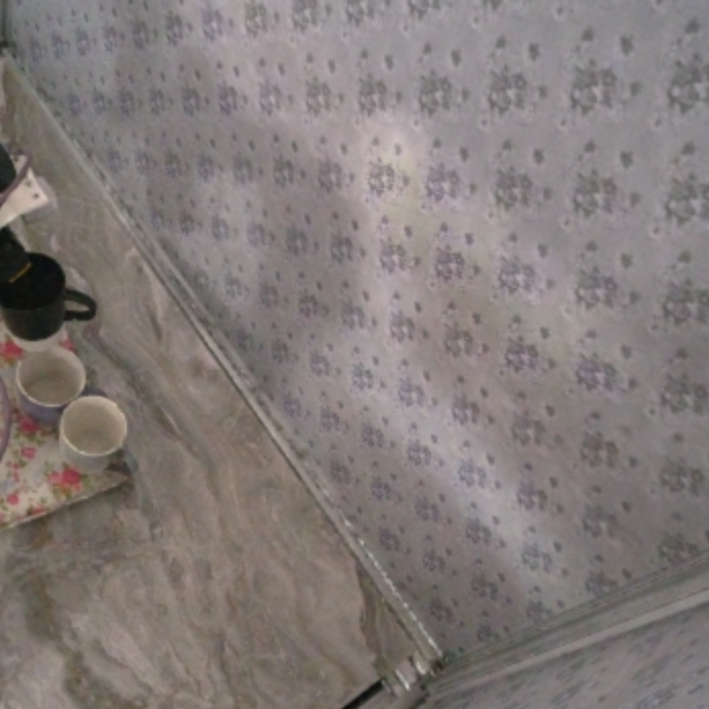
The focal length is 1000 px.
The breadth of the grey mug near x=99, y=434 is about 0.09 m.
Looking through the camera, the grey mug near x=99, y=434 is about 1.32 m away.
